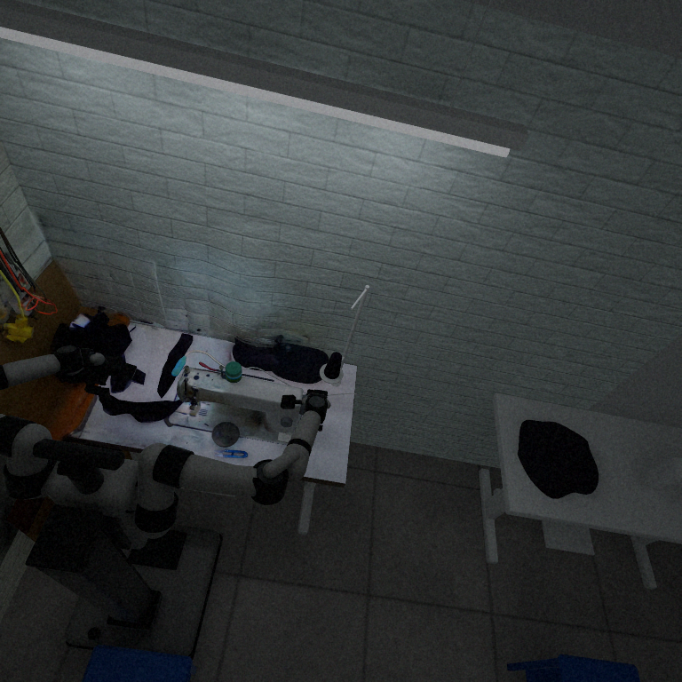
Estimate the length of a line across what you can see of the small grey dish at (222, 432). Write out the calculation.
Physical size: about 9.6 cm
Edges: (216, 443), (235, 424)
Size in the image = sqrt((235 - 216)^2 + (443 - 424)^2) = 27 px
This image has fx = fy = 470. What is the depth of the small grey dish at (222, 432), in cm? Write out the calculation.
Distance = focal length * physical size / size in the image = 470 * 9.6 / 27 = 167.1 cm
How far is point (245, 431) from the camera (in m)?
1.738
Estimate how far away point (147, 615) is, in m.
1.737
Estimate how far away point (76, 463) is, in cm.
98.3
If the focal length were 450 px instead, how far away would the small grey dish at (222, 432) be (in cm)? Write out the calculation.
Distance = focal length * physical size / size in the image = 450 * 9.6 / 27 = 160.0 cm
